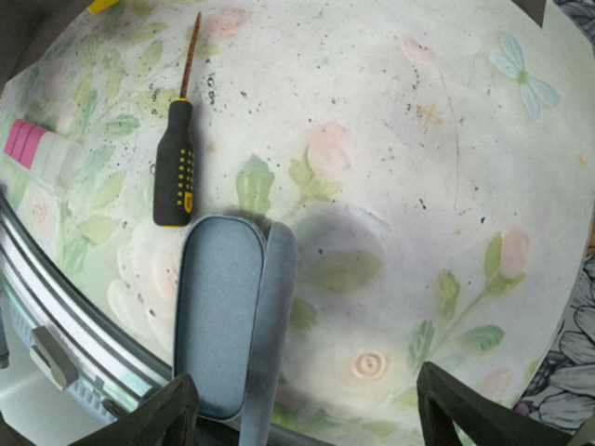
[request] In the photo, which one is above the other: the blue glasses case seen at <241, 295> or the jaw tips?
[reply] the blue glasses case seen at <241, 295>
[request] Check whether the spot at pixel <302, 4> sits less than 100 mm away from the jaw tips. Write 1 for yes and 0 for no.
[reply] 0
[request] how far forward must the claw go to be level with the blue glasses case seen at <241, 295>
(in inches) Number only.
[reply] 3.7
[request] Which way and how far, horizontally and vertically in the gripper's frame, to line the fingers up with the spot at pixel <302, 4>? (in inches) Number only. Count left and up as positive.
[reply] [-0.1, 8.5]
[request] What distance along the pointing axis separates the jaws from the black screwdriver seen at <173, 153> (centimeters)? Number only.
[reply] 10.7
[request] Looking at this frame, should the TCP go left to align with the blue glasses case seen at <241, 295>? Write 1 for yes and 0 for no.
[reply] 1
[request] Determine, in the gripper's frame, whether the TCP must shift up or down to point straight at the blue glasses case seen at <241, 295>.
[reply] down
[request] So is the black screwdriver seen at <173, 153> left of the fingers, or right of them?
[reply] left
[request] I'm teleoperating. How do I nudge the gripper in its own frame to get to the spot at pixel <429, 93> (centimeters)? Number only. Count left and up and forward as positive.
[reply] [-10.9, 12.8, 15.0]
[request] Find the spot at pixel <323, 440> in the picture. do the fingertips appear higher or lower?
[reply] higher
